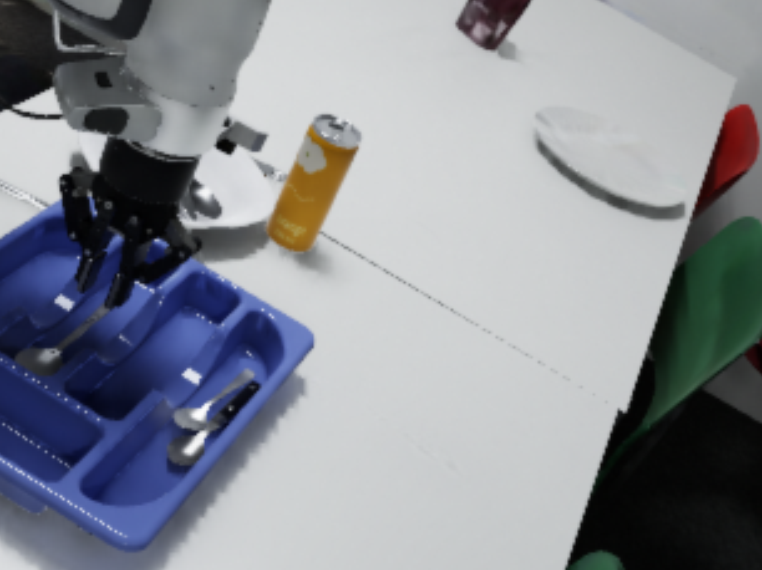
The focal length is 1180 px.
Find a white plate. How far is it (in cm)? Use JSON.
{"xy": [566, 130], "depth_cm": 186.6}
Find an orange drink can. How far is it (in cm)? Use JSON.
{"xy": [300, 207], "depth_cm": 126.1}
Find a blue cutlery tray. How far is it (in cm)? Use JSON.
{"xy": [80, 436], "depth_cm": 91.6}
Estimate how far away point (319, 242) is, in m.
1.334
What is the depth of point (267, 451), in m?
1.028
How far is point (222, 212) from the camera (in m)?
1.291
